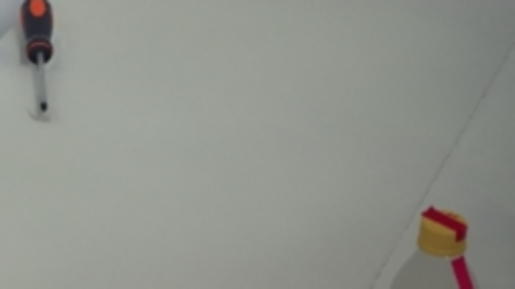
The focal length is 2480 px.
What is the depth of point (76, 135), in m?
1.962
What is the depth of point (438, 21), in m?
2.163
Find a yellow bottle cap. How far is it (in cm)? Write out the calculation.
Pixel: (436, 224)
Endpoints: (419, 224), (465, 234)
Size in the image = √((465 - 419)² + (234 - 224)²) = 47 px
Real size ≈ 2.9 cm
Depth = focal length · real size / size in the image = 2480 · 2.9 / 47 = 153.0 cm
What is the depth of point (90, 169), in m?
1.914
